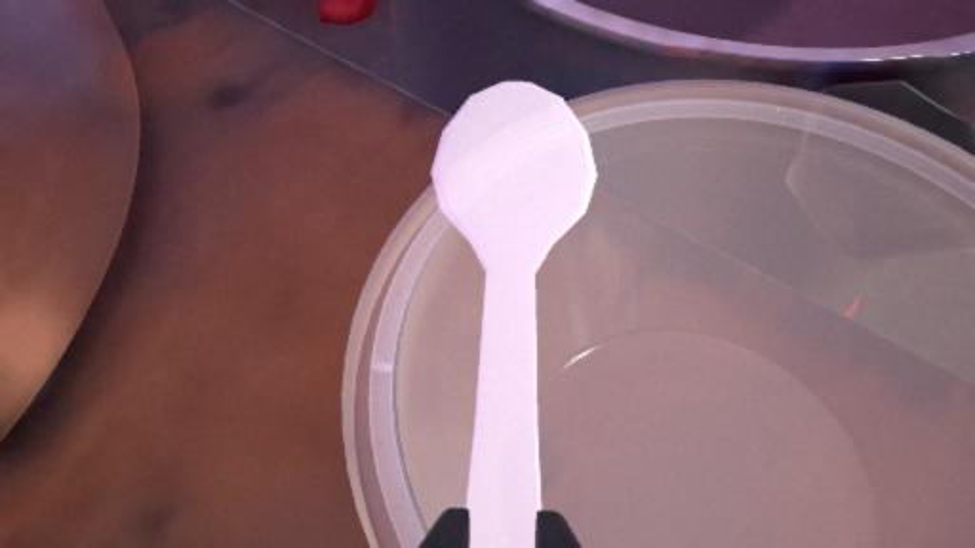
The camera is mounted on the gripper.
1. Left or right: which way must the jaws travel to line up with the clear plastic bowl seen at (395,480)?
Confirmed: left.
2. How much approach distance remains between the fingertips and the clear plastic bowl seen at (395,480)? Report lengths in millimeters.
Looks like 24 mm.
